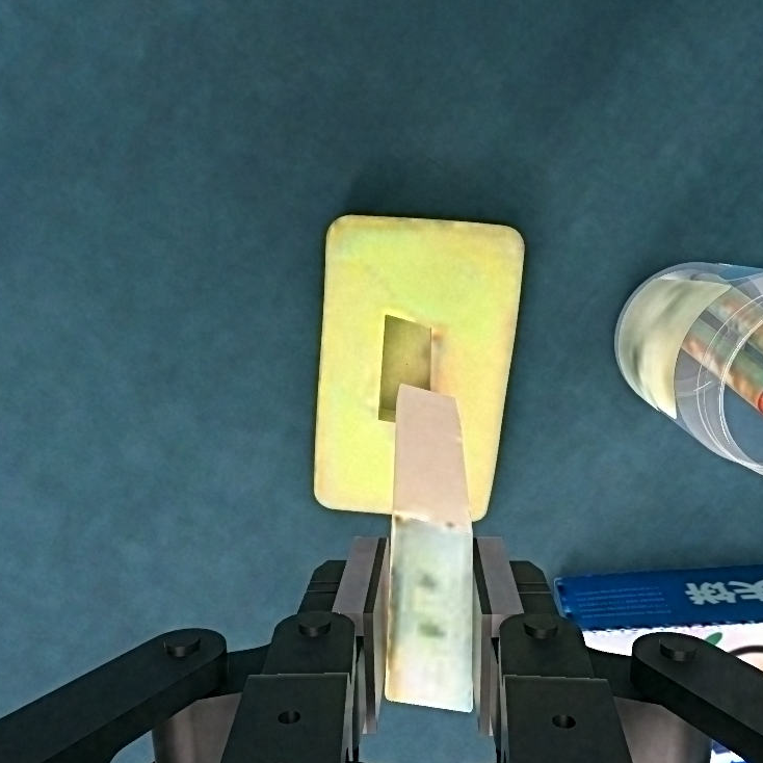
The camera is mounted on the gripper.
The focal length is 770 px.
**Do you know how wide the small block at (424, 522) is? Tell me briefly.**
It measures about 1.5 cm.

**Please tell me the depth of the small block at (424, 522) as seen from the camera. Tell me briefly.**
The camera is 13.5 cm from the small block at (424, 522).

